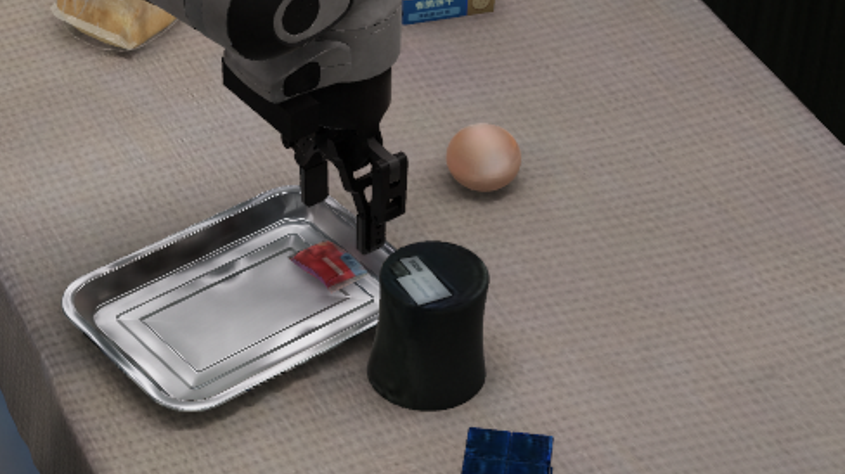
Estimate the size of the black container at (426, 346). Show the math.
True size ≈ 12.8 cm
Edge pixels: (425, 411), (431, 240)
Apparent size = √((431 - 425)² + (411 - 240)²) = 171 px
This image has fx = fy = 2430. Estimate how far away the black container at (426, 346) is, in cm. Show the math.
Distance from the camera = focal length × true size / apparent size = 2430 × 12.8 / 171 = 181.9 cm
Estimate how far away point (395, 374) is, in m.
1.81
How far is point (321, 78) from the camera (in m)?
1.76
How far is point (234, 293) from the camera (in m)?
1.92
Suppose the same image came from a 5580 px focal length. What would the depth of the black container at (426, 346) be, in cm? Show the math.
Distance from the camera = focal length × true size / apparent size = 5580 × 12.8 / 171 = 417.7 cm
